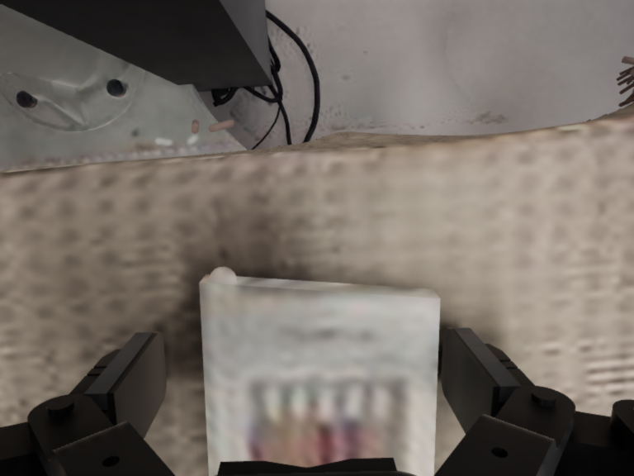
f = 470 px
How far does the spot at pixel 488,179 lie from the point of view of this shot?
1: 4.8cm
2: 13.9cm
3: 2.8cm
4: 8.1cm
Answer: 2
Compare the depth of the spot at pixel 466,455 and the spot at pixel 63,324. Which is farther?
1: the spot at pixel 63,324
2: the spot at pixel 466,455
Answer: 1
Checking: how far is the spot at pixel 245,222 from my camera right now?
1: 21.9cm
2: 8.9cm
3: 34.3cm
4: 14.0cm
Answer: 4
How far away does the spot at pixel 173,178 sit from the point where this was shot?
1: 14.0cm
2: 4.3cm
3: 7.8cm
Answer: 1
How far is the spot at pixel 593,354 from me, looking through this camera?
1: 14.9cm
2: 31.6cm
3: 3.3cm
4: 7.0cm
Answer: 1
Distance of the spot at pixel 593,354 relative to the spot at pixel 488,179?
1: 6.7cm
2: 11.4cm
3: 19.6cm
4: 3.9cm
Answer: 1
